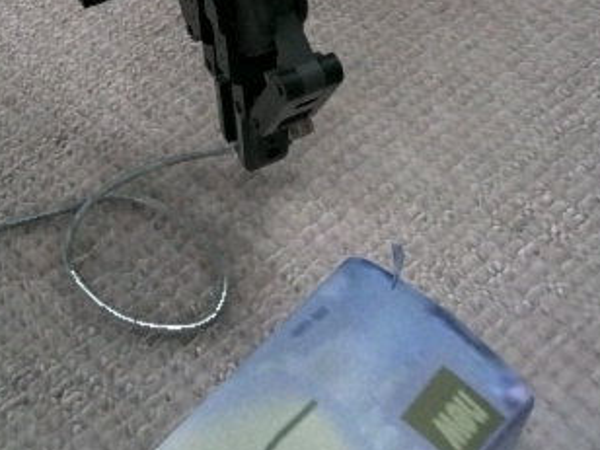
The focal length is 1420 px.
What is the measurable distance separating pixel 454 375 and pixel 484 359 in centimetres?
1.2

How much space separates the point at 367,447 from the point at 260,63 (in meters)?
0.20

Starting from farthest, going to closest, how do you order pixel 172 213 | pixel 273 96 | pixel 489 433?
pixel 172 213, pixel 273 96, pixel 489 433

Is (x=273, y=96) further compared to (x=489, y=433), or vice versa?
(x=273, y=96)

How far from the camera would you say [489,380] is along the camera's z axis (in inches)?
18.24

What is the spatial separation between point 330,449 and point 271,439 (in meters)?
0.02

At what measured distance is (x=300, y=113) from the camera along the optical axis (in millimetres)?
586

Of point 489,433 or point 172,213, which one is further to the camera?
point 172,213

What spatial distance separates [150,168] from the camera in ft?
2.05

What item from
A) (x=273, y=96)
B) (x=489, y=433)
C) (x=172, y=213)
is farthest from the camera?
(x=172, y=213)

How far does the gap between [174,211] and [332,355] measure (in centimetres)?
18.7

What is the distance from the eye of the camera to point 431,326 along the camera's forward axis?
47.6cm

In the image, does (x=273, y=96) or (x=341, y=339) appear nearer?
(x=341, y=339)

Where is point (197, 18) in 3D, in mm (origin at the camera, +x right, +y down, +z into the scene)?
(-42, -85, 588)

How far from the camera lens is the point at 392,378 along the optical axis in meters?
0.46

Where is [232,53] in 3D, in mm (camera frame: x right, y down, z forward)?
(-27, -68, 570)

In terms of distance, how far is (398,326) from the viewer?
18.70 inches

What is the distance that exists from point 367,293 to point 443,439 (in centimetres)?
6.2

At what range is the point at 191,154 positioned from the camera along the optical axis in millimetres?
634

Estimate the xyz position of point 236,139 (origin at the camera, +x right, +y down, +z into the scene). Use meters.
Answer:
(-0.029, -0.039, 0.647)

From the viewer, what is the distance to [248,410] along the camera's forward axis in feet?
1.47

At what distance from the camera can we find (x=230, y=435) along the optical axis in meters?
0.44
